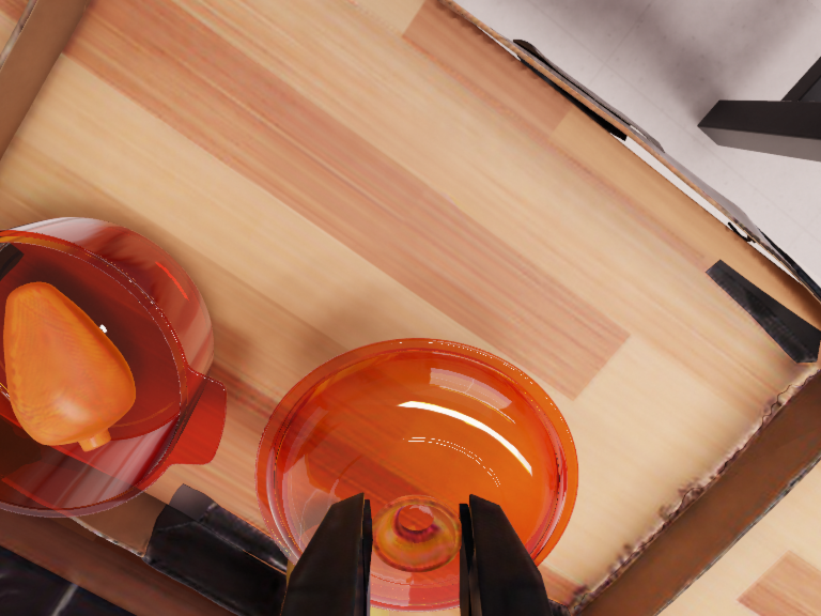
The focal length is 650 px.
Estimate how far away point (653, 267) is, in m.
0.211
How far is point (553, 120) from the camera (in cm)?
19.6
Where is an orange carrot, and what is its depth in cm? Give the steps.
Location: (72, 405)
Endpoints: (4, 321), (109, 426)
Size in the image = √((109 - 4)² + (426 - 321)²) = 148 px
Real size ≈ 4.2 cm
Distance from the camera = focal length × real size / size in the image = 650 × 4.2 / 148 = 18.4 cm
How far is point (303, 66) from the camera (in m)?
0.190
